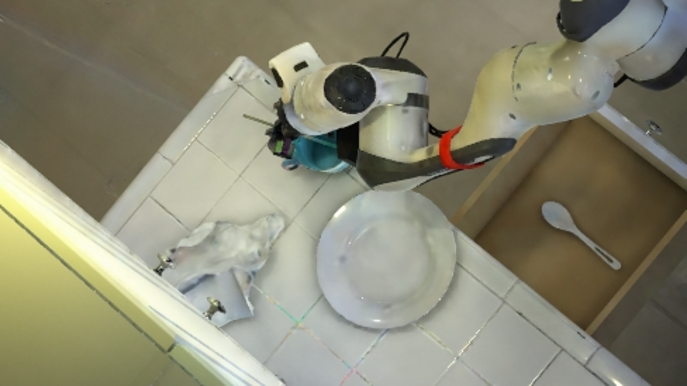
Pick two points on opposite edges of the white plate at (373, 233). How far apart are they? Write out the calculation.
True span ≈ 21.1 cm
Opposite edges: (315, 259), (455, 259)
Apparent span = 455 − 315 = 140 px
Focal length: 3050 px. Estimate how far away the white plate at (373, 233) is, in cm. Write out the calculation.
Depth = focal length × true span ÷ apparent span = 3050 × 21.1 ÷ 140 = 459.7 cm
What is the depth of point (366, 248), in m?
4.481
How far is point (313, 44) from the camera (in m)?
5.629
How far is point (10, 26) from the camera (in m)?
5.831
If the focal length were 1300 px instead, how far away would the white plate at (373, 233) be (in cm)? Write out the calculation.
Depth = focal length × true span ÷ apparent span = 1300 × 21.1 ÷ 140 = 195.9 cm
